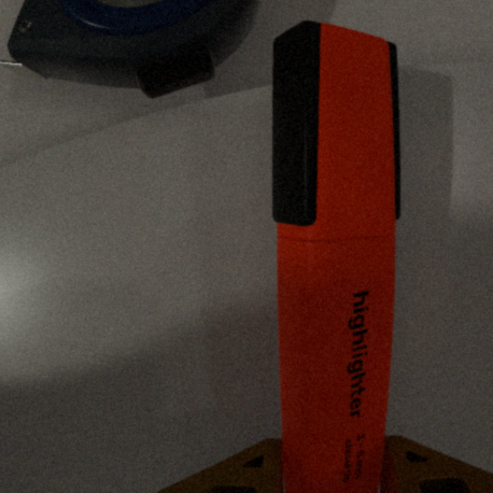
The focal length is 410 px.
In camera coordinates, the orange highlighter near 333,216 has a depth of 8 cm.
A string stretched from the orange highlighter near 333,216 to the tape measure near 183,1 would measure 7 cm.
